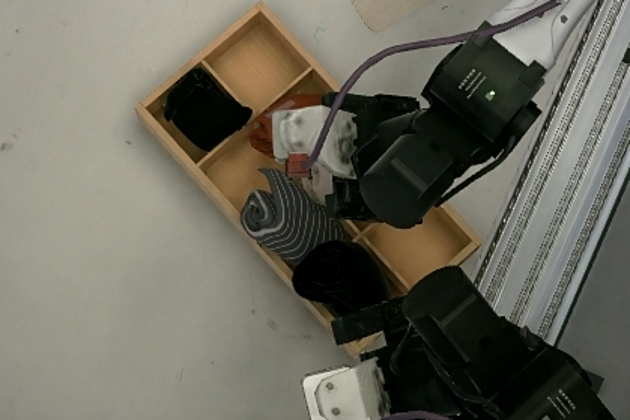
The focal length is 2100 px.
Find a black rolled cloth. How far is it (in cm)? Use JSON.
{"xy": [342, 286], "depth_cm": 188.3}
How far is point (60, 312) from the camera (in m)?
1.96
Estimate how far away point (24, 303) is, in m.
1.97
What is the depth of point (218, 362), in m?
1.96
